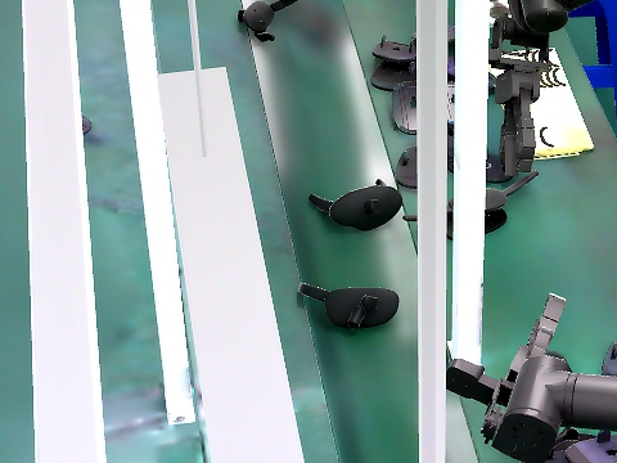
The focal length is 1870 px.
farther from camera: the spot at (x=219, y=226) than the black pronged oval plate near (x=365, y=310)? no
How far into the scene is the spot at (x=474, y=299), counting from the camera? 2.94 m
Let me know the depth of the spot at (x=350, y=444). 2.91 m
